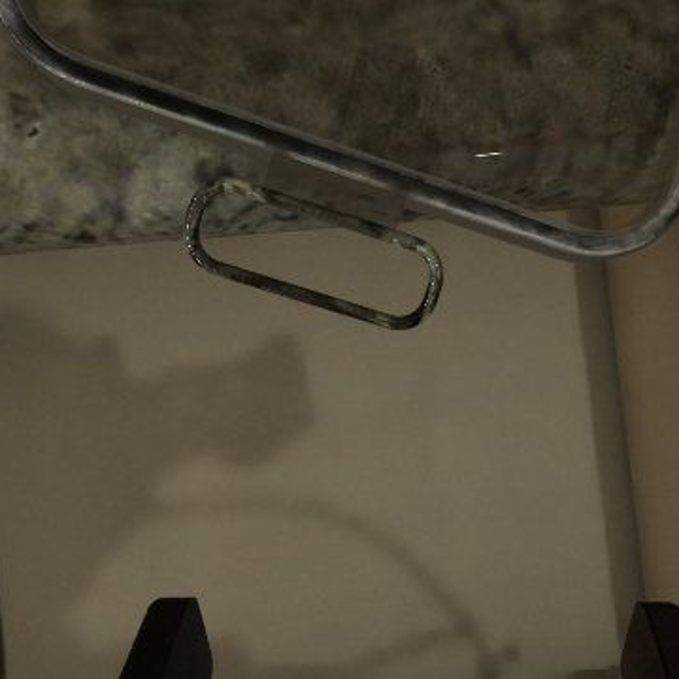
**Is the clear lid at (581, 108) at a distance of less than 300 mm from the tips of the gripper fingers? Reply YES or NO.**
YES

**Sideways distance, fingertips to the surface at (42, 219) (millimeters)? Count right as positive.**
-101

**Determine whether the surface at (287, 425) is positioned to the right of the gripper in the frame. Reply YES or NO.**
NO

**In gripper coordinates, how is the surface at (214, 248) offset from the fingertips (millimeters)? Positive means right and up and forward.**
[-99, -13, 202]

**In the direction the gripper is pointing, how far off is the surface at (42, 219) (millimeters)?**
83

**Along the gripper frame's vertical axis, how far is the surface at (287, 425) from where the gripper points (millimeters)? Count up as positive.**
-89

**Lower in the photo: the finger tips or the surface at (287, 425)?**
the finger tips

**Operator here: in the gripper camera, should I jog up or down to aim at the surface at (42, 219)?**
up

